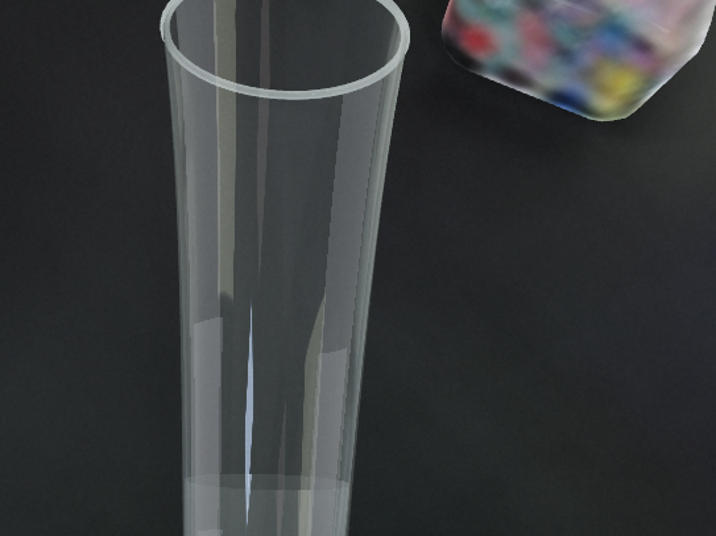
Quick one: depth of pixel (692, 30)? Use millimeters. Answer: about 197 mm
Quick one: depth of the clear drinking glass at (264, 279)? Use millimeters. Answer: about 162 mm
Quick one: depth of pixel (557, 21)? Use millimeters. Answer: about 199 mm
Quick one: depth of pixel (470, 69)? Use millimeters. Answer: about 223 mm
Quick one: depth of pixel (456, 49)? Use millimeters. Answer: about 218 mm
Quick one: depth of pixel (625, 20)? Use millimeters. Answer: about 195 mm
